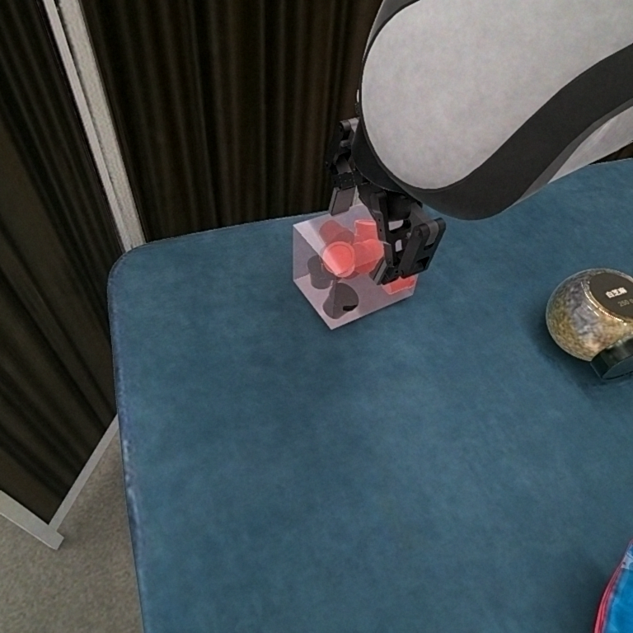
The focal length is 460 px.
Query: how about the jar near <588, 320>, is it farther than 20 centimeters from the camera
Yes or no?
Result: Yes
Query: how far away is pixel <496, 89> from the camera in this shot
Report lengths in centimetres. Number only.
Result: 14.8
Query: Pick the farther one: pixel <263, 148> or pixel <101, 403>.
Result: pixel <101, 403>
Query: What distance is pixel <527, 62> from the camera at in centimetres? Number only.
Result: 13.9
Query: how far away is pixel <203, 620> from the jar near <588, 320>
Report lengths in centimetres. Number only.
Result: 42.6
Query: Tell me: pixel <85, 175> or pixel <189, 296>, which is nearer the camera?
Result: pixel <189, 296>
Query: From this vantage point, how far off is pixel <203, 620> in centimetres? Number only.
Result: 33.2
